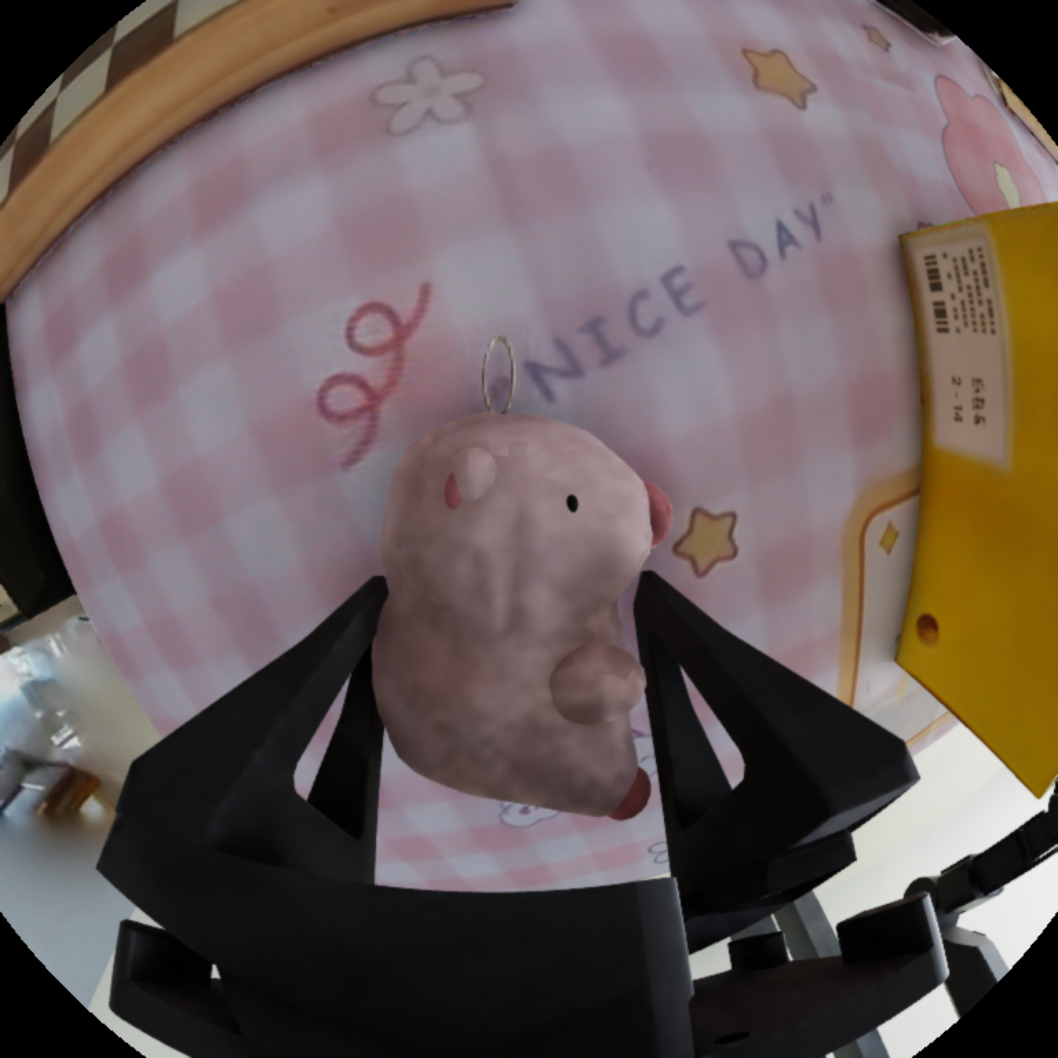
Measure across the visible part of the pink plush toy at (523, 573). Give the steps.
True span ~ 5.3 cm
Opposite edges: (381, 562), (629, 582)
Span in pixels = sqrt((629 - 381)**2 + (582 - 562)**2) = 249 px
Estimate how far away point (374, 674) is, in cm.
9.6
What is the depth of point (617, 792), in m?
0.088
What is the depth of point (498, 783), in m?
0.085
